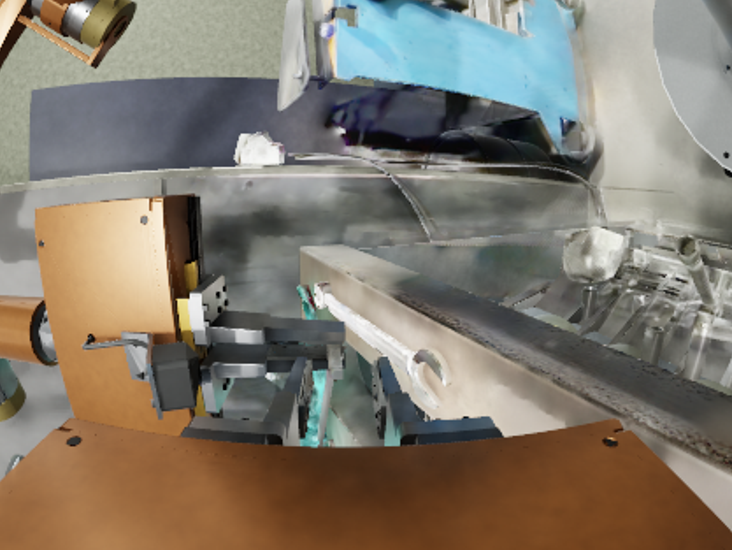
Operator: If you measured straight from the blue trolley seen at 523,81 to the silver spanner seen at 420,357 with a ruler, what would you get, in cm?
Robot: ~92.1 cm
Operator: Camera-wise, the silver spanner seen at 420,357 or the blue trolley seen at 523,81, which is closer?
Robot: That's the silver spanner.
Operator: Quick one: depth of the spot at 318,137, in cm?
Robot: Roughly 129.6 cm.
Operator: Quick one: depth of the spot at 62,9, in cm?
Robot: It's roughly 26.2 cm from the lens.
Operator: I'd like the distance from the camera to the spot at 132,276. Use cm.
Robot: 16.1 cm or so.
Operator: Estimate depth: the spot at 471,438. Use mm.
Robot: The depth is 94 mm.
